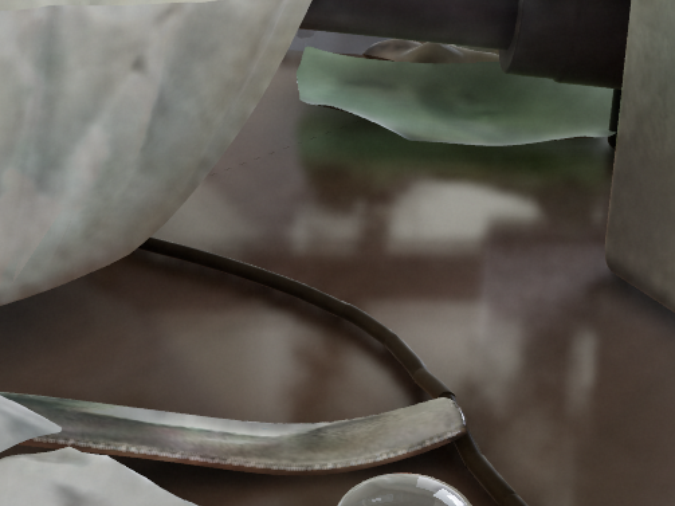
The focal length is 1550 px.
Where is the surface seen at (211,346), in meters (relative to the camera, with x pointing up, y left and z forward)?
(-0.016, 0.022, 0.267)

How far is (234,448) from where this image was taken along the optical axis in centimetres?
22.1

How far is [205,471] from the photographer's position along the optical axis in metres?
0.222

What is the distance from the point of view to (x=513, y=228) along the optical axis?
33.9 centimetres

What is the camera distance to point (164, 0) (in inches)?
12.95

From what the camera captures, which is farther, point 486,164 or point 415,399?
point 486,164

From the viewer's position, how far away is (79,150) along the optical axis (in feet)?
0.740

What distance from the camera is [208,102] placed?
0.771ft

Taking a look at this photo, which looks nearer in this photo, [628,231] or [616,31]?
[628,231]

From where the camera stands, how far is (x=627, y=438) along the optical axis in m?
0.240

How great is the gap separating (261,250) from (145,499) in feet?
0.474

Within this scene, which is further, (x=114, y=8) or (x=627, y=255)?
(x=627, y=255)

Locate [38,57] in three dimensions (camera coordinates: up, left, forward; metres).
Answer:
(0.026, 0.041, 0.212)

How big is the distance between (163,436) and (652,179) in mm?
118

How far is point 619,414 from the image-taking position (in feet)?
0.814

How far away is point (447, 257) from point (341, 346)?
5.6cm

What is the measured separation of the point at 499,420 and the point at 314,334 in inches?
1.75
